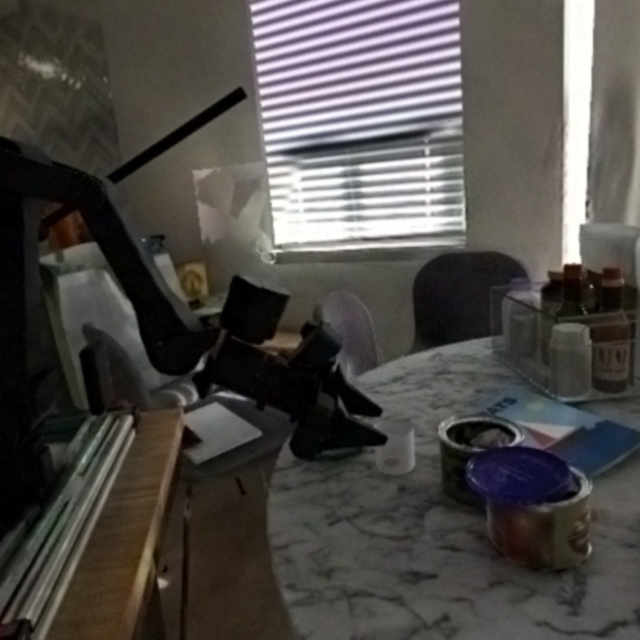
> what is distance of the surface at x=325, y=427 to the camera
Use centimetres. Format: JSON
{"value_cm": 51.5}
> what is distance of the container located at x=560, y=366 to the camera
Use centimetres. Format: JSON
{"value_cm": 73.4}
> what is distance of the blue lid located at x=537, y=482 to the camera
Use centimetres. Format: JSON
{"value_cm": 45.1}
> what is distance of the surface at x=605, y=573 to the camera
Use centimetres. Format: JSON
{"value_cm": 43.8}
> what is distance of the surface at x=442, y=468 to the camera
Use centimetres. Format: JSON
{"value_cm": 56.2}
> what is distance of the surface at x=430, y=392 to the camera
Use centimetres. Format: JSON
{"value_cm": 83.1}
> Let me know the depth of the surface at x=62, y=548. Use centimetres. Format: JSON
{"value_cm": 50.9}
